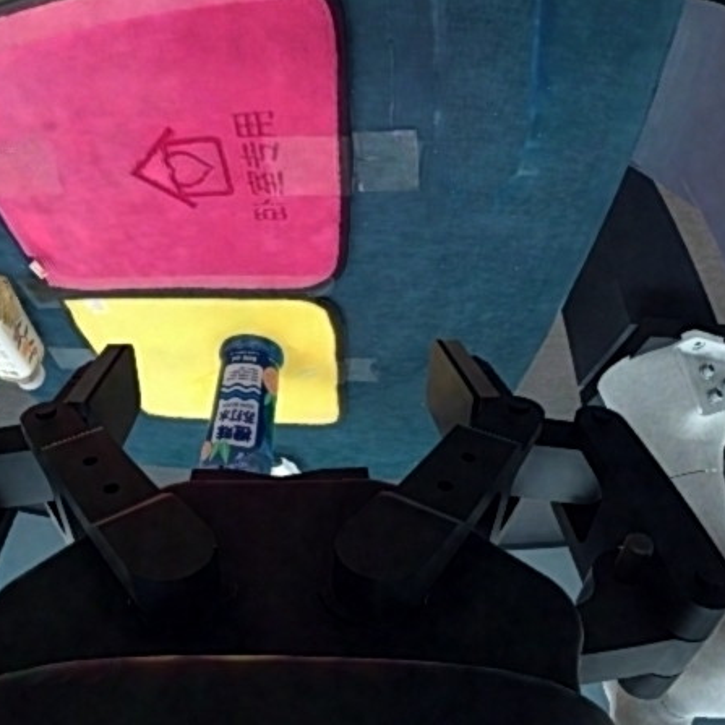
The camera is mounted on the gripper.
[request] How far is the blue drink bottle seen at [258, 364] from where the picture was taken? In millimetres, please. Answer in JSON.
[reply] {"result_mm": 513}
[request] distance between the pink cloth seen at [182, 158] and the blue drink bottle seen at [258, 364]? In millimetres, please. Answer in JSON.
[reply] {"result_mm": 235}
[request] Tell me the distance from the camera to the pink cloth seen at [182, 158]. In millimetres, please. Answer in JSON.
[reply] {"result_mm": 327}
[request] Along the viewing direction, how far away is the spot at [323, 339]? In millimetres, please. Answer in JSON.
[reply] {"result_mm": 532}
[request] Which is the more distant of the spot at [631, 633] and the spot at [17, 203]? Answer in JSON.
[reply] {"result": "spot at [17, 203]"}
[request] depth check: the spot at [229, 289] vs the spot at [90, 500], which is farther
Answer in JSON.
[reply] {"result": "spot at [229, 289]"}
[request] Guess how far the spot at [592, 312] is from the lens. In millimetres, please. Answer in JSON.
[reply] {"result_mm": 601}
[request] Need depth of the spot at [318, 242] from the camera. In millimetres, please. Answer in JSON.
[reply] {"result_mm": 406}
